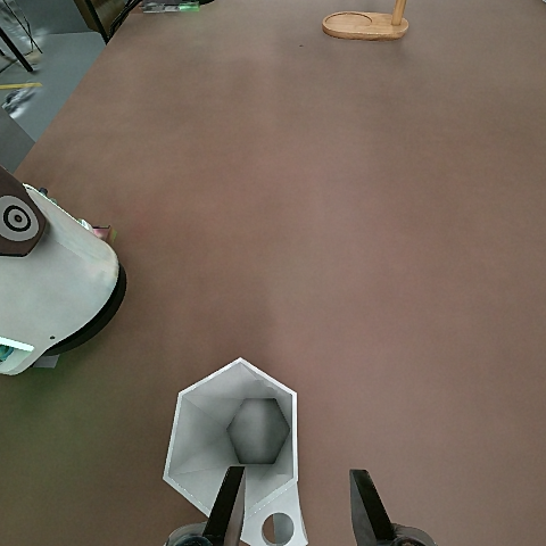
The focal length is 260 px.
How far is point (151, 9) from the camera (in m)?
0.798
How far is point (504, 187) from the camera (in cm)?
39.4
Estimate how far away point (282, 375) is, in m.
0.272
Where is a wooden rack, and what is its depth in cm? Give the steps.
Pixel: (378, 25)
Edge pixels: (327, 34), (404, 18)
Span in pixels = √((404 - 327)² + (34 - 18)²) = 79 px
Real span ≈ 20.7 cm
Depth = focal length · real span / span in pixels = 260 · 20.7 / 79 = 68.1 cm
